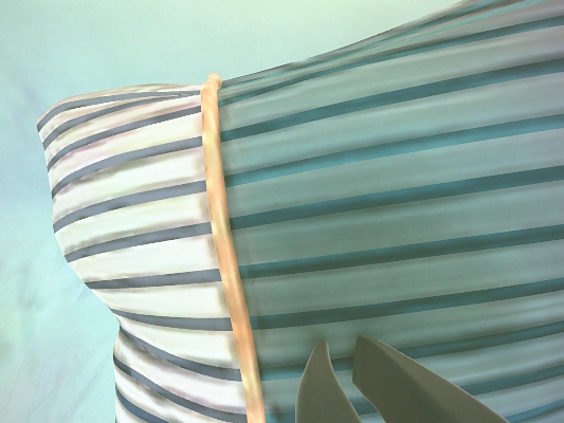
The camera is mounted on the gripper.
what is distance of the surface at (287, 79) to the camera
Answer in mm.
117 mm
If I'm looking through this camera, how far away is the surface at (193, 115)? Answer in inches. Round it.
5 in
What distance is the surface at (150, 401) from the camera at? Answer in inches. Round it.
5 in
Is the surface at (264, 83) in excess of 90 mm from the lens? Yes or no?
Yes
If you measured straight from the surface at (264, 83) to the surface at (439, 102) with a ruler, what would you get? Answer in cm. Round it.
9 cm
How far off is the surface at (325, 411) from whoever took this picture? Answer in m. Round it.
0.06 m
